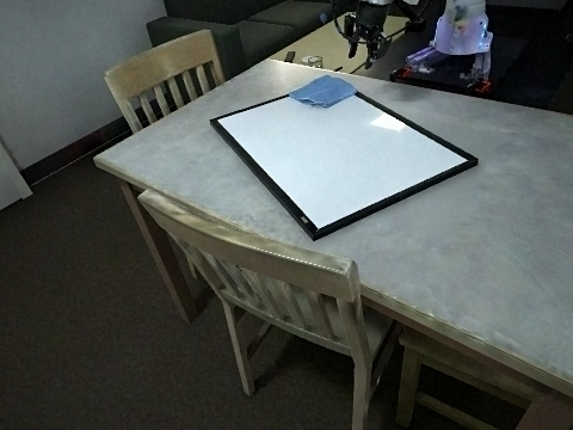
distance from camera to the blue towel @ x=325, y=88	1261 millimetres
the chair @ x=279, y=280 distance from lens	690 millimetres
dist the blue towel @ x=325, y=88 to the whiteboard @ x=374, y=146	346 millimetres
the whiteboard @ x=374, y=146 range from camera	1008 millimetres
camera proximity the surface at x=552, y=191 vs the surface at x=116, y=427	the surface at x=552, y=191
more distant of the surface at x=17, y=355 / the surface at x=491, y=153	the surface at x=17, y=355
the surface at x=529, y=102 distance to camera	1166 millimetres
